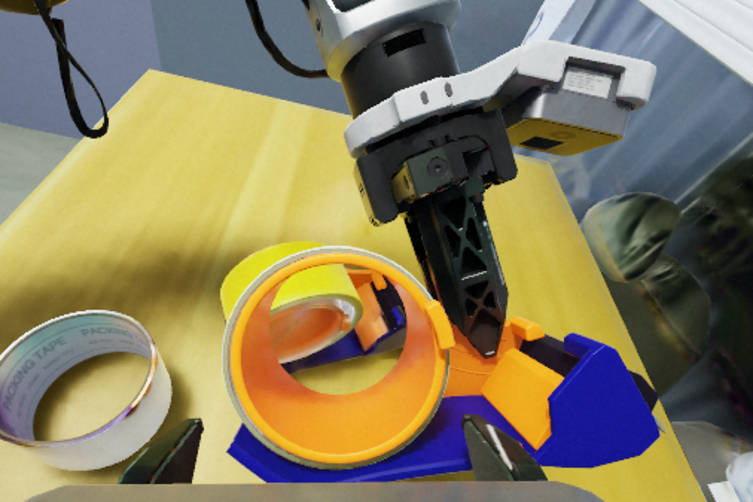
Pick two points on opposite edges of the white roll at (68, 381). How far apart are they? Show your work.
Real size ≈ 9.3 cm
Edge pixels: (42, 323), (106, 465)
Size in pixels = √((106 - 42)² + (465 - 323)²) = 156 px
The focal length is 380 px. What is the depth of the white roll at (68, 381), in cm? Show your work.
Distance from the camera = focal length × real size / size in pixels = 380 × 9.3 / 156 = 22.7 cm
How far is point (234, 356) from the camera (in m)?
0.129
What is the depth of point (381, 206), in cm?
15.8
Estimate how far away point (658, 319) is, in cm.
56.6
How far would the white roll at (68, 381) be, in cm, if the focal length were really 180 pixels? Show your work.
Distance from the camera = focal length × real size / size in pixels = 180 × 9.3 / 156 = 10.7 cm
